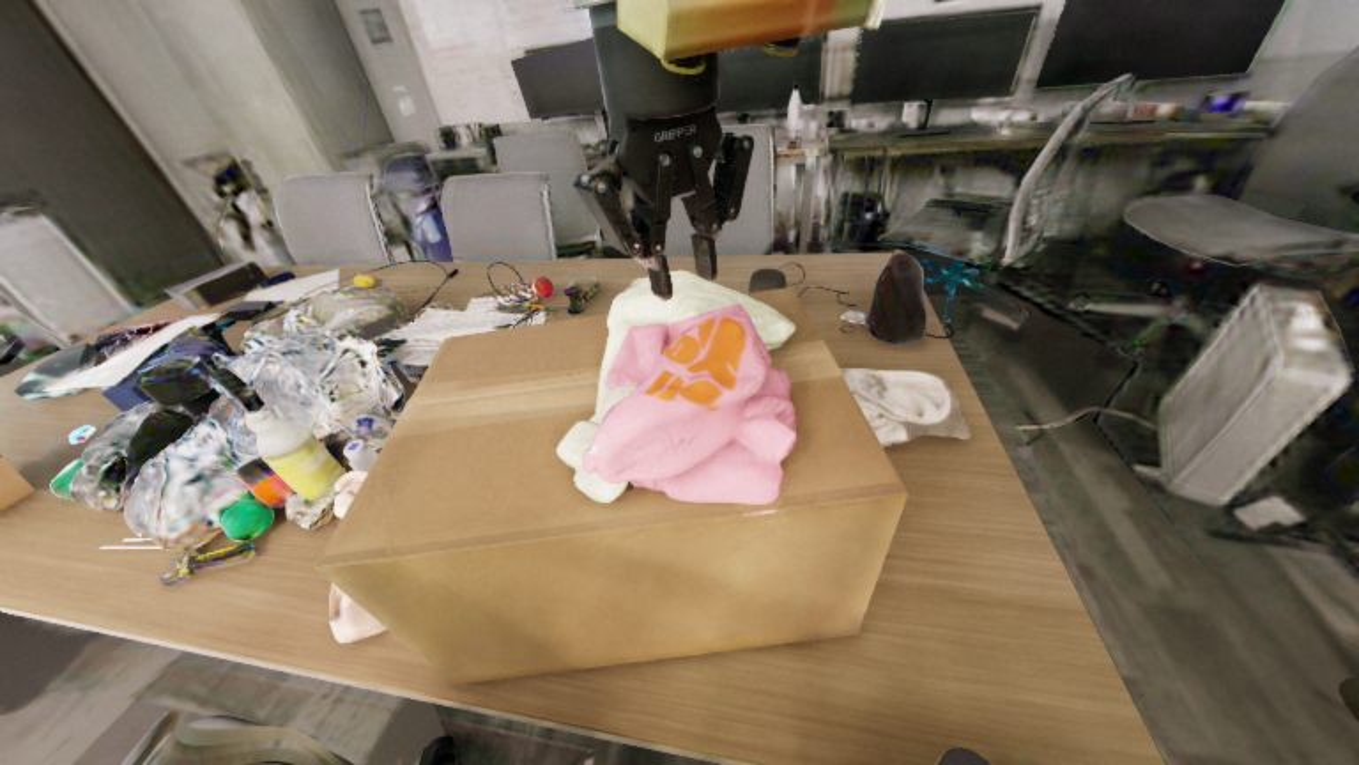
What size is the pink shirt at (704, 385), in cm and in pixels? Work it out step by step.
Physical span ≈ 17.9 cm
Opposite edges: (676, 499), (724, 308)
Apparent span = √((724 - 676)² + (499 - 308)²) = 197 px
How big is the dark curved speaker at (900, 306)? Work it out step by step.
Physical span ≈ 17.1 cm
Opposite edges: (891, 343), (913, 258)
Apparent span = √((913 - 891)² + (343 - 258)²) = 88 px
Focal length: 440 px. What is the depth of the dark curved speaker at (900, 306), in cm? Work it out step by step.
Distance from the camera = focal length × physical span / apparent span = 440 × 17.1 / 88 = 85.5 cm
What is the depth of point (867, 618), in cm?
50.4
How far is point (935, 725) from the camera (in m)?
0.425
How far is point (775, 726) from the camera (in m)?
0.436
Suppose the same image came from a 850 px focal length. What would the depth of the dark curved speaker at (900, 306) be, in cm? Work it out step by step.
Distance from the camera = focal length × physical span / apparent span = 850 × 17.1 / 88 = 165.2 cm
